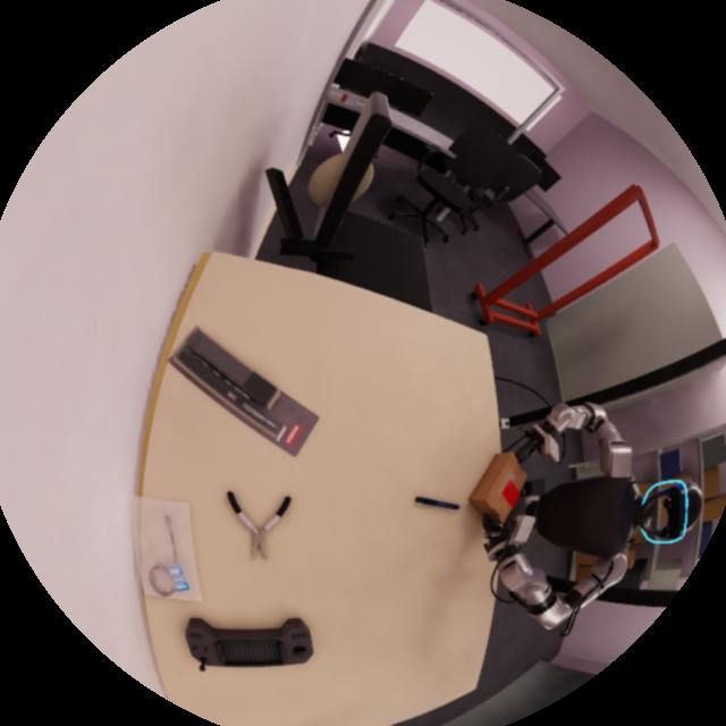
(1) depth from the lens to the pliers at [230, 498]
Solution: 349 millimetres
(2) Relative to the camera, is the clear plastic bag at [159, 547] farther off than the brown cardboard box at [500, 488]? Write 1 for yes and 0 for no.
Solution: 0
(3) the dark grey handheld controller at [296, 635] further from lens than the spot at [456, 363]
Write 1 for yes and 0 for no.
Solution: 0
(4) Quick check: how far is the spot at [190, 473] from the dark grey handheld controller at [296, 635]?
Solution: 330 millimetres
